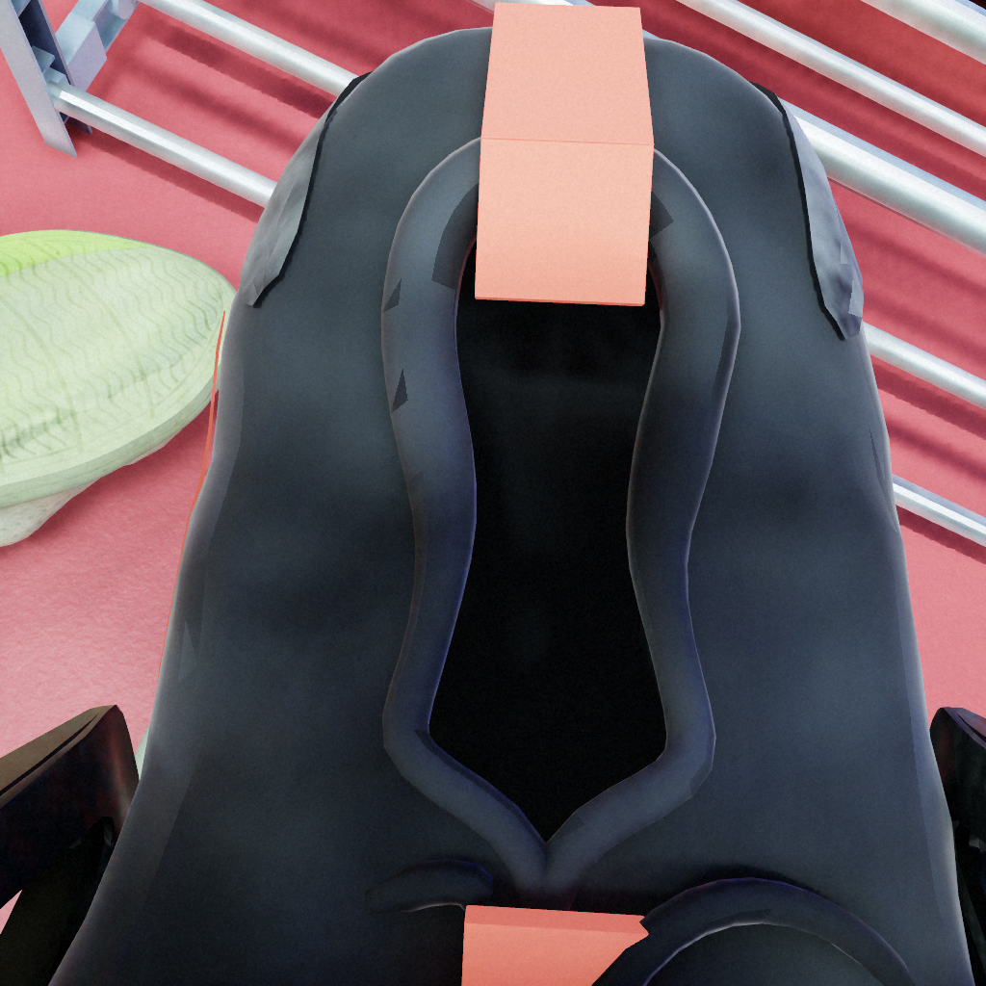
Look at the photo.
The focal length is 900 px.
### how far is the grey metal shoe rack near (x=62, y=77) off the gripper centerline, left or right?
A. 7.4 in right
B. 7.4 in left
B

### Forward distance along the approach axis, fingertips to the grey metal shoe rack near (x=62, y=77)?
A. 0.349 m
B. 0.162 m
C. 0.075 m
A

